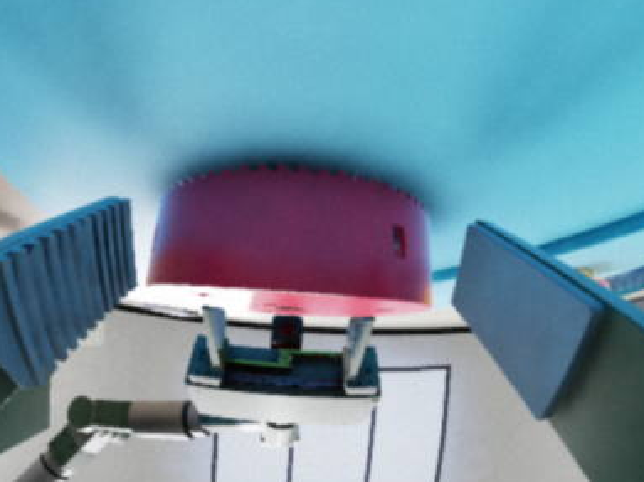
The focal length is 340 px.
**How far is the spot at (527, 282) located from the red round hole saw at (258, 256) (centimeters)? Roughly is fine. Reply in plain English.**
distance from the spot at (527, 282) to the red round hole saw at (258, 256) is roughly 6 centimeters

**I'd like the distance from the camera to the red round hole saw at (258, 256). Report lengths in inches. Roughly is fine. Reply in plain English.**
The distance between the lens and the red round hole saw at (258, 256) is 3 inches.

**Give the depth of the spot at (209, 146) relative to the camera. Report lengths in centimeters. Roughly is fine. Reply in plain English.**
From the viewpoint of this photo, the spot at (209, 146) is 8 centimeters away.

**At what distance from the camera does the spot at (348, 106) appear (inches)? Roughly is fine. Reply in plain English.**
The spot at (348, 106) lies at roughly 3 inches from the camera.

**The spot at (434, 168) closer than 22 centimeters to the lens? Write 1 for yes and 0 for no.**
1

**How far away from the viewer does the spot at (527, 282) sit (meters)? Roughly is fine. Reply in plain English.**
From the lens, the spot at (527, 282) is about 0.06 meters away.

